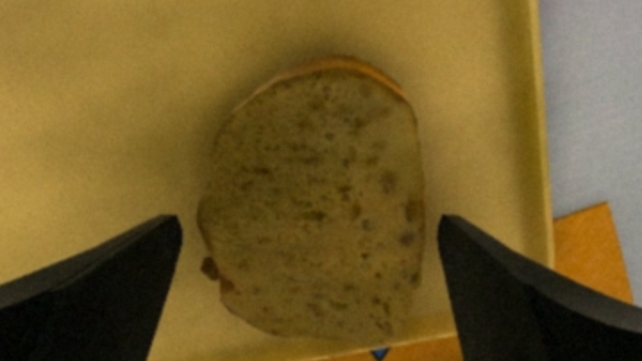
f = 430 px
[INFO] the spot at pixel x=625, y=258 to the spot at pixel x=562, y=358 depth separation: 11 centimeters.
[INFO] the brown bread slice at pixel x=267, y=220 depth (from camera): 15 centimeters.
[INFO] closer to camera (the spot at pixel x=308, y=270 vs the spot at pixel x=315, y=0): The spot at pixel x=315, y=0.
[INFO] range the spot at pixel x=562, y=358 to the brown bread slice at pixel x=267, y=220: 9 centimeters.
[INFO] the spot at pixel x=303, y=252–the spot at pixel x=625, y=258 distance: 14 centimeters.
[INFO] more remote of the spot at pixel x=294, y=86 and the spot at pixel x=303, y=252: The spot at pixel x=303, y=252.
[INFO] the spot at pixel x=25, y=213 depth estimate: 18 centimeters.
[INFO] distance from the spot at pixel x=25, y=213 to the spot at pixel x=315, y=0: 14 centimeters.
